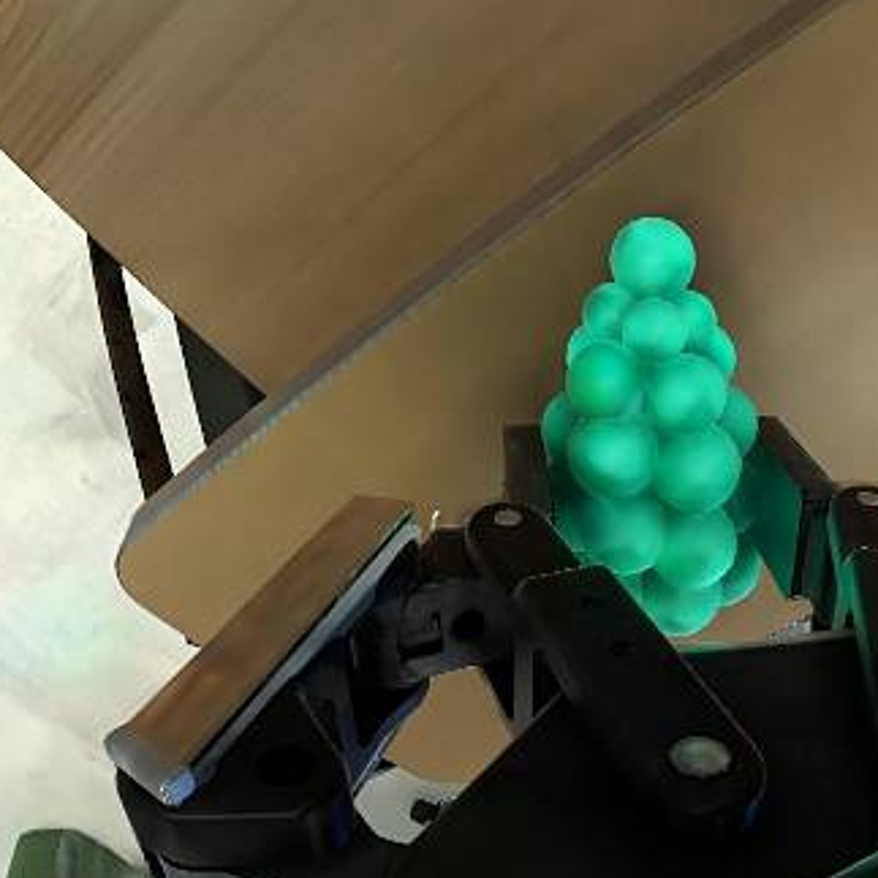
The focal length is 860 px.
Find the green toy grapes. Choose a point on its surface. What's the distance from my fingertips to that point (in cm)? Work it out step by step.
Where the fingertips would meet: at (638, 460), depth ≈ 17.3 cm
Green toy grapes: at (631, 482), depth ≈ 14.1 cm
Ahead = object depth - fingertip depth = 14.1 - 17.3 = -3.2 cm
Right of the fingertips ≈ -0.5 cm
Down from the fingertips ≈ 0.2 cm
Total distance = sqrt(ahead^2 + right^2 + down^2) = sqrt((-3.2)^2 + (-0.5)^2 + 0.2^2) = 3.2 cm
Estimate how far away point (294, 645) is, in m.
0.089
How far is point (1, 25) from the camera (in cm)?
24.4
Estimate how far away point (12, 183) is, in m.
0.953
